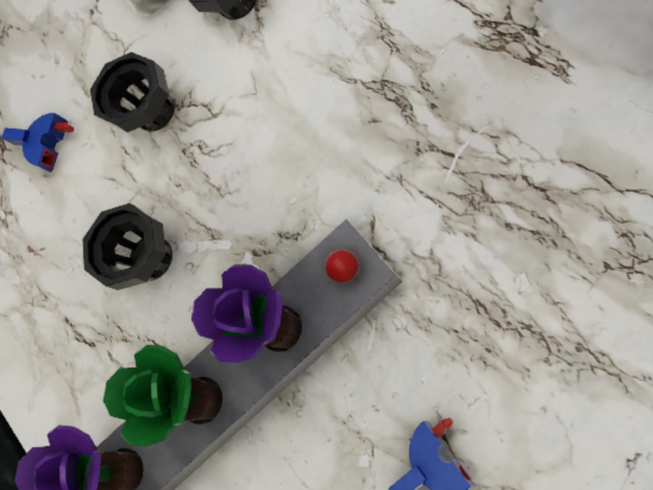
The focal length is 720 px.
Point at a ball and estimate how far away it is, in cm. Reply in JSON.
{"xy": [338, 262], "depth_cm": 37.2}
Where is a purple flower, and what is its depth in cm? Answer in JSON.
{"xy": [230, 319], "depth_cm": 34.1}
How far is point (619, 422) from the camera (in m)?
0.343
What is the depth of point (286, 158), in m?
0.435
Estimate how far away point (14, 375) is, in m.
0.445
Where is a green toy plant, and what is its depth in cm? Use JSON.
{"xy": [150, 393], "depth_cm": 34.7}
